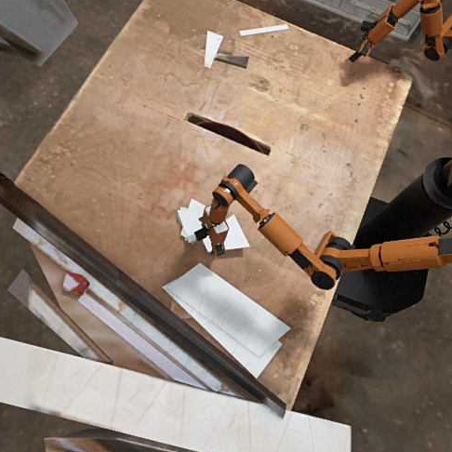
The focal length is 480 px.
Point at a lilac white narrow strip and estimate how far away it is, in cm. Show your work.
Location: (108, 316)
Edges: (81, 296), (191, 385)
Span in pixels = sqrt((191 - 81)^2 + (385 - 296)^2) = 141 px
Real span: about 39.2 cm
Depth = focal length * real span / span in pixels = 480 * 39.2 / 141 = 133.4 cm
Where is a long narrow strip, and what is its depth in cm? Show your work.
Location: (32, 289)
Edges: (14, 279), (96, 360)
Span in pixels = sqrt((96 - 14)^2 + (360 - 279)^2) = 115 px
Real span: about 33.1 cm
Depth = focal length * real span / span in pixels = 480 * 33.1 / 115 = 138.2 cm
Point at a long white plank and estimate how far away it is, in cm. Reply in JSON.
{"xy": [115, 399], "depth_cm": 126.0}
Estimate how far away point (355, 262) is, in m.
1.122
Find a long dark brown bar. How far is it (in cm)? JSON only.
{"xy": [49, 221], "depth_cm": 142.6}
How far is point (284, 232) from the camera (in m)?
1.101
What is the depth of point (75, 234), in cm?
142.6
